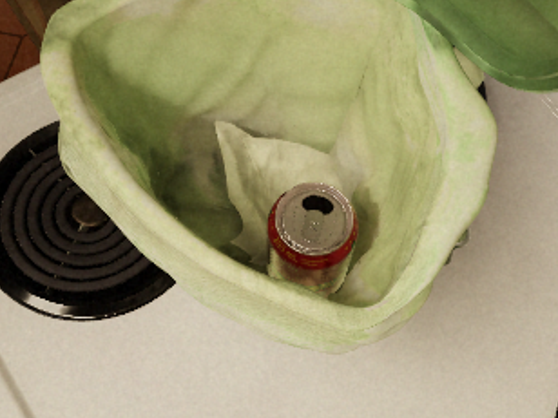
1. What depth would a depth sensor at the camera report for the pale green liner bag at <379, 91>? Give it in cm. Leave out the unit.
61.5
2. Hey, which is nearer the camera, the surface at <236, 71> or the bin at <544, 53>?
bin at <544, 53>
3. Not the pixel distance, the real one: how far is the bin at <544, 53> from the surface at <482, 380>? Give it in cm. Leave out the unit.
32.4
4. As seen in the photo, which lies farther from the camera: the surface at <368, 391> or the surface at <209, 254>?
surface at <368, 391>
5. Looking at this photo, would you say the surface at <316, 344> is nearer to the camera than the surface at <319, 127>? Return a boolean.
true
